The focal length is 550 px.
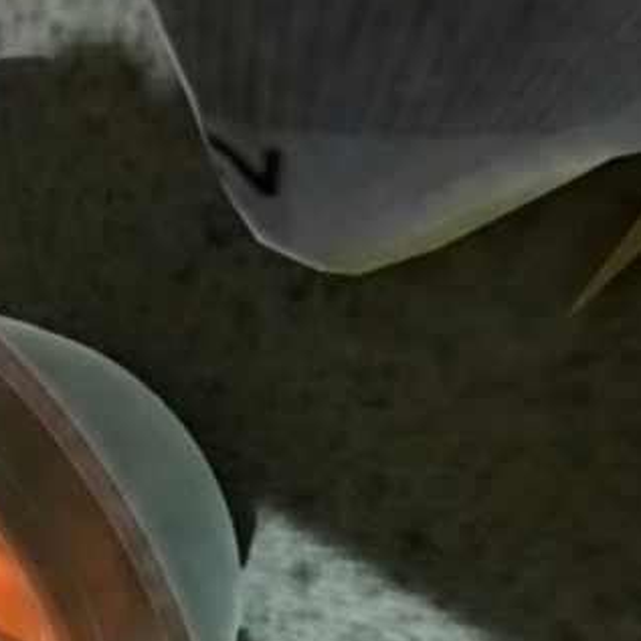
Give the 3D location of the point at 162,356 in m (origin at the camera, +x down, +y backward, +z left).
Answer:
(0.011, -0.134, 0.041)

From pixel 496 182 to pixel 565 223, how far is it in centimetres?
5.6

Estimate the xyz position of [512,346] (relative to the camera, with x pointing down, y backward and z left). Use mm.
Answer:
(8, -107, -31)

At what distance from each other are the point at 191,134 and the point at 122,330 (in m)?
0.046

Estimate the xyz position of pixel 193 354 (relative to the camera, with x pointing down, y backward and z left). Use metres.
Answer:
(0.010, -0.131, 0.032)

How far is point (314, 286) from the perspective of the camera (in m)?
0.119

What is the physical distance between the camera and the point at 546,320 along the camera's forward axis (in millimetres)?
105

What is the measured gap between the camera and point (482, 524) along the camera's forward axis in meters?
0.110

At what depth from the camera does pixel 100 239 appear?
0.451ft

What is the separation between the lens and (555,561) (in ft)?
0.349

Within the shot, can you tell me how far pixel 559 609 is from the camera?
0.106 meters

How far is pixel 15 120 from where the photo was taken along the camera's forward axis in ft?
0.469

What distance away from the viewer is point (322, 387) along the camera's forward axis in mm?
120

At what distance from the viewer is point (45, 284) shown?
14.6cm
